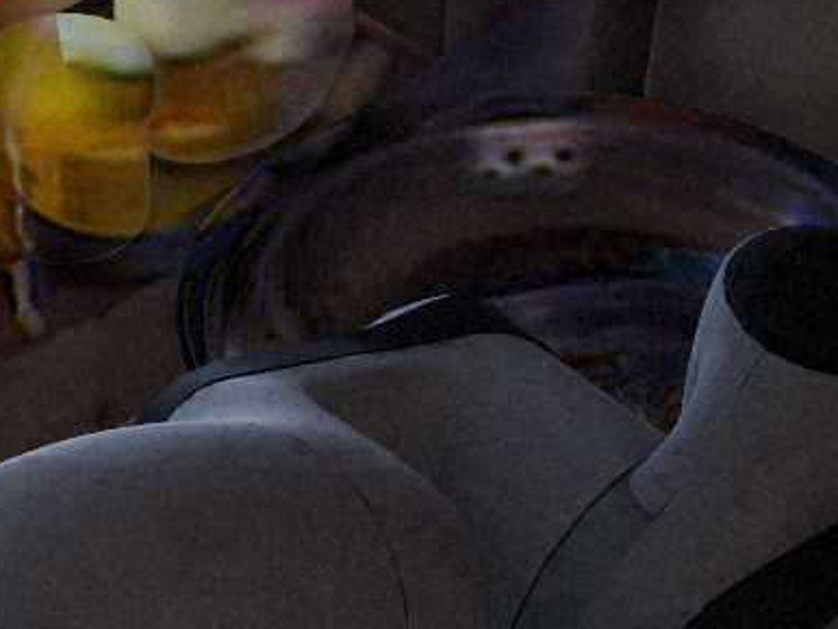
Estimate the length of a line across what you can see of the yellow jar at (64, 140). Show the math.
Actual span ~ 12.8 cm
Endpoints: (64, 13), (64, 264)
Span in the image = 264 - 13 = 251 px
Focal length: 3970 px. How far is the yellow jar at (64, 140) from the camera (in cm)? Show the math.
Distance from the camera = focal length * actual span / span in the image = 3970 * 12.8 / 251 = 202.5 cm
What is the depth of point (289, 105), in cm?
206.5
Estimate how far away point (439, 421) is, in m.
1.251
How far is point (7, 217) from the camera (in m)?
2.005
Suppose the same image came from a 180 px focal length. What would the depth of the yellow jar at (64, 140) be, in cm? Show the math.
Distance from the camera = focal length * actual span / span in the image = 180 * 12.8 / 251 = 9.2 cm
